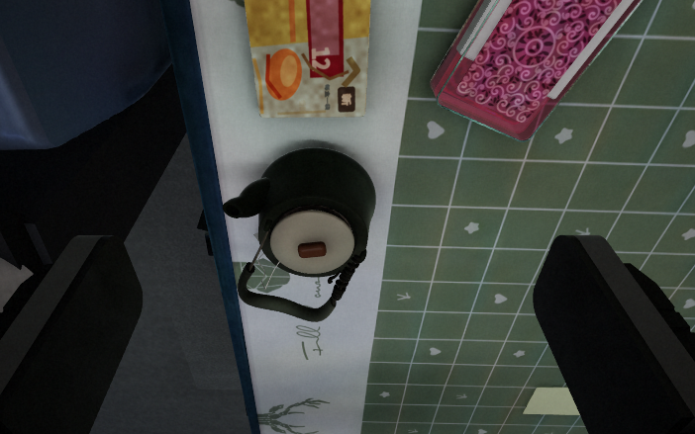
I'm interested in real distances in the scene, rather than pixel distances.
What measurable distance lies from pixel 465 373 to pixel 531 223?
241 mm

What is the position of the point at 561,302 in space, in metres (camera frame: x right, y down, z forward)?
(0.041, 0.016, 0.085)

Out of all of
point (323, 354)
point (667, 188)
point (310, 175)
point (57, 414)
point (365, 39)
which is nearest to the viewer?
point (57, 414)

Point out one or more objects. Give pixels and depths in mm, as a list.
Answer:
- dark green kettle (347,189): 309 mm
- pink patterned packet (546,14): 259 mm
- round kettle lid (295,239): 307 mm

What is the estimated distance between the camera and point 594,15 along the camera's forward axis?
0.852ft

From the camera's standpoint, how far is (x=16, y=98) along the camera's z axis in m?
0.376

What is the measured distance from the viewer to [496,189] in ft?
1.224

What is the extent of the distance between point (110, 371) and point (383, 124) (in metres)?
0.280

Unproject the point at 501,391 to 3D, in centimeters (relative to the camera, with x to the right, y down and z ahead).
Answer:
(19.9, 22.7, 57.7)

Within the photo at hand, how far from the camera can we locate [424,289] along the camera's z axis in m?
0.450

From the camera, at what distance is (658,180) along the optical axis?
0.371 meters

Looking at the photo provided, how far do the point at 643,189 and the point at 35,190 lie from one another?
0.561m

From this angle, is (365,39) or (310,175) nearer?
(365,39)

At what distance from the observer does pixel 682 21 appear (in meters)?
0.291

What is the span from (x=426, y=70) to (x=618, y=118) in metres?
0.153

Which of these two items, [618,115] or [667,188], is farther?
[667,188]

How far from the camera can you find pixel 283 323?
0.482 metres

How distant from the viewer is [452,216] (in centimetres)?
39.0
